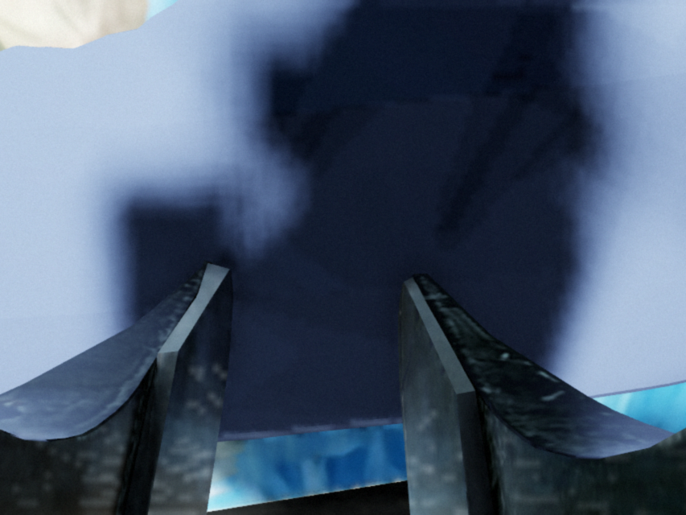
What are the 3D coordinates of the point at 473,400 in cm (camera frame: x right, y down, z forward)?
(1.5, 1.6, 9.2)

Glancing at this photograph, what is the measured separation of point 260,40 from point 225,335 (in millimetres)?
52

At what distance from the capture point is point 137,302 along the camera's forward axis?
0.157 meters

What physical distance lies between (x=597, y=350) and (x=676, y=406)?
0.064 m

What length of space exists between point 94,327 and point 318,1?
0.256ft

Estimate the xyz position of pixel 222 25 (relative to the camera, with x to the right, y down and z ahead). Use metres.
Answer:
(-0.020, -0.038, 0.133)

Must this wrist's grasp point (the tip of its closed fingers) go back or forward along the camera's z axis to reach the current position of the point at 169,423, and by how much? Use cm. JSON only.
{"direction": "back", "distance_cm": 5.2}

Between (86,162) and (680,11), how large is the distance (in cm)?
10.4

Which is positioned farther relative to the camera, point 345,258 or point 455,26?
point 345,258

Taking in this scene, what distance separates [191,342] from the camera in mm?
105

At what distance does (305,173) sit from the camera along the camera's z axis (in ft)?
0.473

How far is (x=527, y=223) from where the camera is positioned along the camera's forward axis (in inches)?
5.95

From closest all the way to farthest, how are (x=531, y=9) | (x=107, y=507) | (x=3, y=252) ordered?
(x=107, y=507), (x=531, y=9), (x=3, y=252)

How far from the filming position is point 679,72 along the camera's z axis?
0.450 ft

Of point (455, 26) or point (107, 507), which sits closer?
point (107, 507)

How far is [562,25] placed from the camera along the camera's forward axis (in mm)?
131

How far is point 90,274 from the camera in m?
0.154

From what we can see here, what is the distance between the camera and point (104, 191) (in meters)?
0.145

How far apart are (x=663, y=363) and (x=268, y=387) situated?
0.287ft

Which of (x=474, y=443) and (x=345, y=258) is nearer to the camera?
(x=474, y=443)

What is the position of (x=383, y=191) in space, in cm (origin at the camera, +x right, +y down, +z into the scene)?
(0.7, -1.2, 14.7)

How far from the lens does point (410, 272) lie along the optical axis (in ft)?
0.513

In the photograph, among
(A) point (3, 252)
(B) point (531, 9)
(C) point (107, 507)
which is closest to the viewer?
(C) point (107, 507)

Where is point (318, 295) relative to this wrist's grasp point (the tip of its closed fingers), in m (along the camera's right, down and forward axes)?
(0.000, 0.006, 0.013)

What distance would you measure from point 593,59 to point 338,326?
0.229 ft

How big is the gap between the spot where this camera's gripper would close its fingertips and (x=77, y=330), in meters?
0.052

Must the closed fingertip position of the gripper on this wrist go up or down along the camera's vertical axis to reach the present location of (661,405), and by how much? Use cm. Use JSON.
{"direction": "down", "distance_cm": 3.9}
